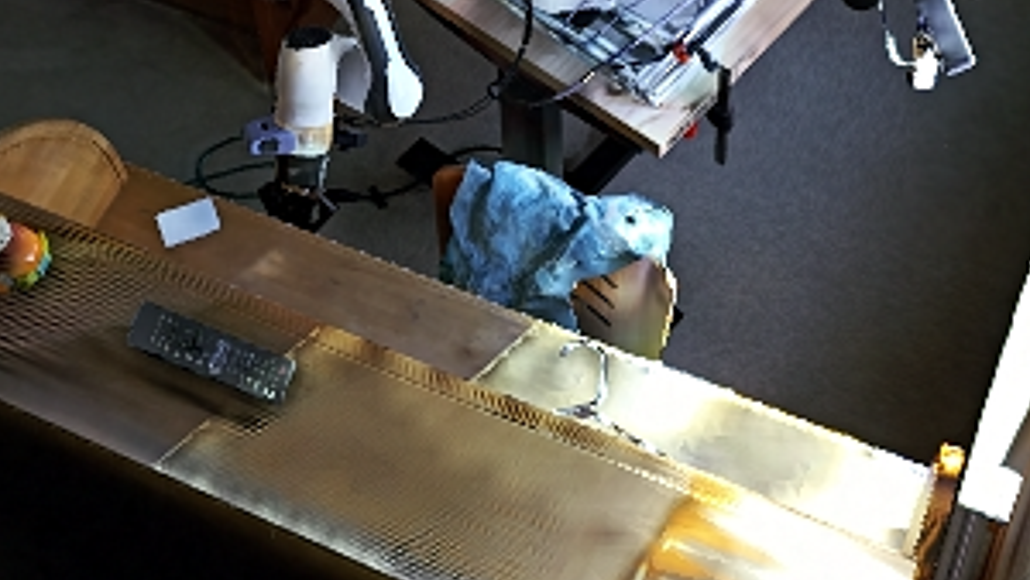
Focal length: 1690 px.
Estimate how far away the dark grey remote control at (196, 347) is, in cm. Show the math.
Real span ≈ 18.8 cm
Edges: (134, 322), (287, 384)
Span in pixels = √((287 − 134)² + (384 − 322)²) = 165 px
Distance from the camera = focal length × real span / span in pixels = 1690 × 18.8 / 165 = 192.6 cm
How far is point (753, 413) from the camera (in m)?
2.226
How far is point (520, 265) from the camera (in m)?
2.426
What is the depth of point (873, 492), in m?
2.143
